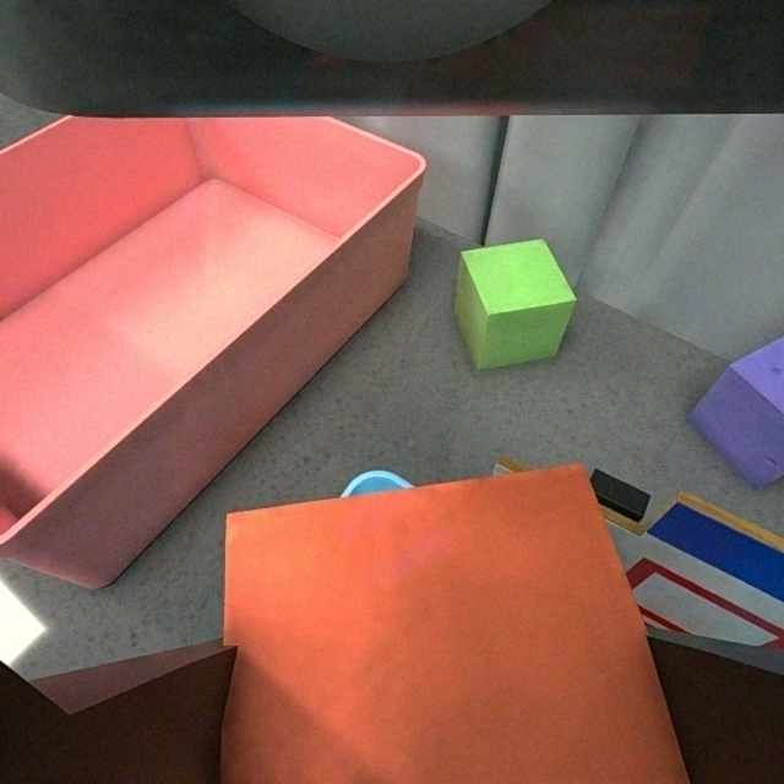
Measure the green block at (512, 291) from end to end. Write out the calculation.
Actual span ~ 8.4 cm
Opposite edges: (504, 245), (525, 362)
Span in the image = sqrt((525 - 504)**2 + (362 - 245)**2) = 119 px
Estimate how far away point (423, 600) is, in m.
0.081
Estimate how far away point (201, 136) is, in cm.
48.7
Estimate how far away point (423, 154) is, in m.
0.446
